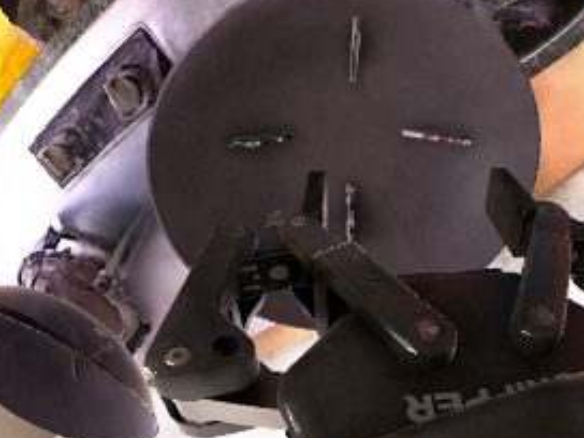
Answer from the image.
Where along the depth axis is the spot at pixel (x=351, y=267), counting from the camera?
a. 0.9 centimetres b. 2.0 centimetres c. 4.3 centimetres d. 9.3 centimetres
d
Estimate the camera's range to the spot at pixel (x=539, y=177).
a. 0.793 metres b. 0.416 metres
b
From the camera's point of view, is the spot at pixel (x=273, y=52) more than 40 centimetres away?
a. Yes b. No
b
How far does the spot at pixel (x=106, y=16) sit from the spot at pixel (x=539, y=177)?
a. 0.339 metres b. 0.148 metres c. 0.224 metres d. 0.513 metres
d
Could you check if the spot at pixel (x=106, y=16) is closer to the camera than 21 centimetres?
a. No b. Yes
a
